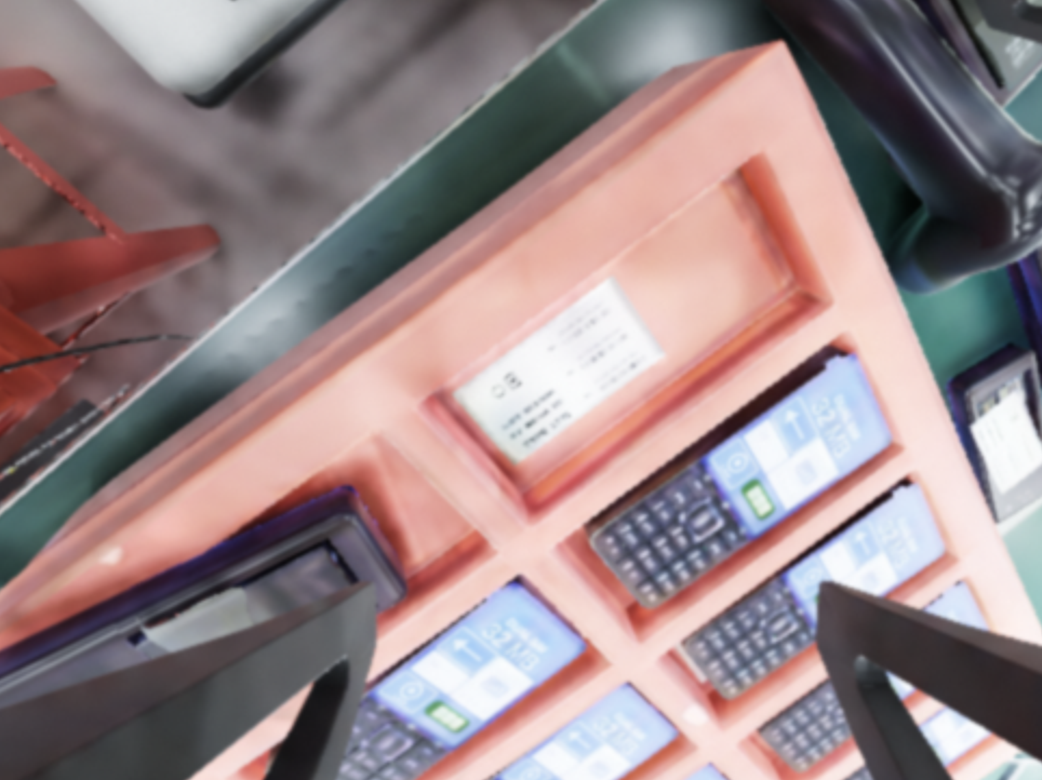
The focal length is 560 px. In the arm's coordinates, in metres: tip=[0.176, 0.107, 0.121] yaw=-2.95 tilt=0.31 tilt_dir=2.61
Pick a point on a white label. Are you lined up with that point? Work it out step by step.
White label: at (573, 381)
Going straight down, the gripper lands at: (526, 421)
Error right in the image ≈ 0.017 m
Error up in the image ≈ 0.013 m
Image right, in the arm's axes = (cos(yaw), sin(yaw)) = (cos(-2.95), sin(-2.95)) = (-0.982, -0.190)
Image up, in the arm's axes = (-sin(yaw), cos(yaw)) = (0.190, -0.982)
Move = error right · image right + error up · image up = 0.017 · (-0.982, -0.190) + 0.013 · (0.190, -0.982) = (-0.014, -0.016) m
Goal = tip + move = (0.176, 0.107) + (-0.014, -0.016) = (0.162, 0.091) m
Distance to move = √((-0.014)² + (-0.016)²) = 0.021 m
Lined up (within 0.02 m)? 0.021 ≥ 0.02, so no
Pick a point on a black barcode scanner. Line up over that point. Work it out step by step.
Black barcode scanner: at (960, 163)
Going straight down, the gripper lands at: (526, 421)
Error right in the image ≈ 0.166 m
Error up in the image ≈ 0.080 m
Image right, in the arm's axes = (cos(yaw), sin(yaw)) = (cos(-2.95), sin(-2.95)) = (-0.982, -0.190)
Image up, in the arm's axes = (-sin(yaw), cos(yaw)) = (0.190, -0.982)
Move = error right · image right + error up · image up = 0.166 · (-0.982, -0.190) + 0.080 · (0.190, -0.982) = (-0.148, -0.110) m
Goal = tip + move = (0.176, 0.107) + (-0.148, -0.110) = (0.028, -0.003) m
Distance to move = √((-0.148)² + (-0.110)²) = 0.184 m
Already lined up (within 0.02 m)? 0.184 ≥ 0.02, so no
